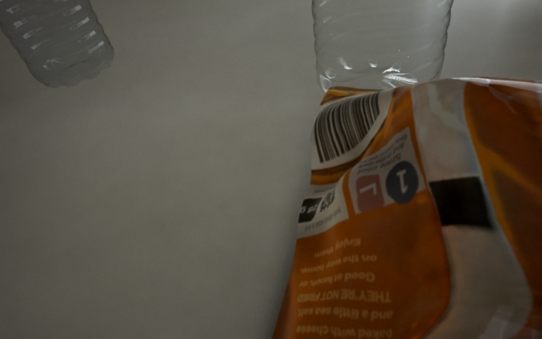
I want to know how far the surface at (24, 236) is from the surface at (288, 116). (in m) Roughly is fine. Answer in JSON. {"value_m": 0.14}
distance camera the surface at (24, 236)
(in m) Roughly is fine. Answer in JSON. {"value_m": 0.15}
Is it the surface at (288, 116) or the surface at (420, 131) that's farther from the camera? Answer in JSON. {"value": "surface at (288, 116)"}
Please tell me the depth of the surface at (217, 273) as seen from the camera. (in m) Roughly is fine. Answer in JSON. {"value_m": 0.12}
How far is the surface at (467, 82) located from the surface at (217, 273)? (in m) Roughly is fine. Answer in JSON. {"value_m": 0.10}
